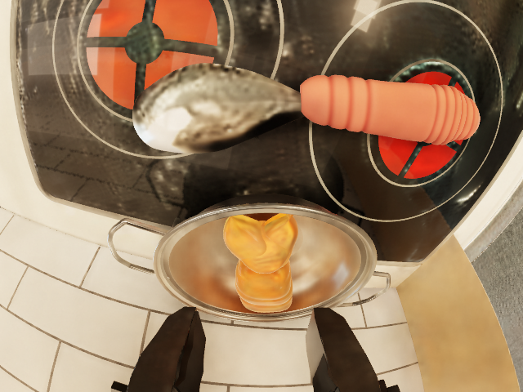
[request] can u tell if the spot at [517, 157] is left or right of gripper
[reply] Confirmed: right.
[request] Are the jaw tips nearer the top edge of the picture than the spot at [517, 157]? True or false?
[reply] False.
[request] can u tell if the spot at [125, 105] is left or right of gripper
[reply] Confirmed: left.
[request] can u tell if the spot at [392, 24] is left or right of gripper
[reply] Confirmed: right.
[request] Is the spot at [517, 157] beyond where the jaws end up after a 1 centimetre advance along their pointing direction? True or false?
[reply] True
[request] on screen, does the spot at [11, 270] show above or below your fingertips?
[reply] In the image, the spot at [11, 270] is above the fingertips.
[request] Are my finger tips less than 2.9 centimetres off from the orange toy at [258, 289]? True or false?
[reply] True
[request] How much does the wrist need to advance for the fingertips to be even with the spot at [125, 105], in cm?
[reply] About 1.8 centimetres.
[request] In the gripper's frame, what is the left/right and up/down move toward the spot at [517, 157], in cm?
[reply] You'd move 17.5 centimetres to the right and 7.6 centimetres up.
